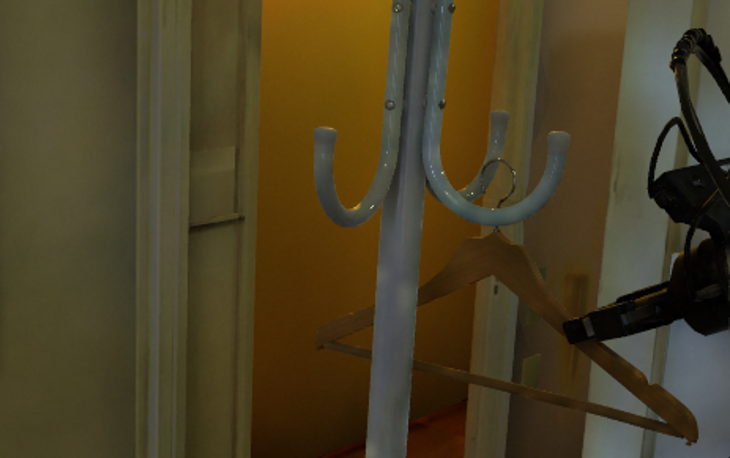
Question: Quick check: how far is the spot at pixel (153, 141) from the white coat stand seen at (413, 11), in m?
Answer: Looks like 1.11 m.

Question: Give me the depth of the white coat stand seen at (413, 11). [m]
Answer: 1.11 m from the camera.

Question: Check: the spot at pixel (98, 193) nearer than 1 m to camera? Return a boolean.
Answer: False

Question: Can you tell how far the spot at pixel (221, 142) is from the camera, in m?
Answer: Close to 2.30 m.

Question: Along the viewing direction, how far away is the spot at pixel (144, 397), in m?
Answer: About 2.24 m.

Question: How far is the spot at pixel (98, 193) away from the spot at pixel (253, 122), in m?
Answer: About 0.35 m apart.

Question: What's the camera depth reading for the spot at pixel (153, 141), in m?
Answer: 2.15 m, roughly.

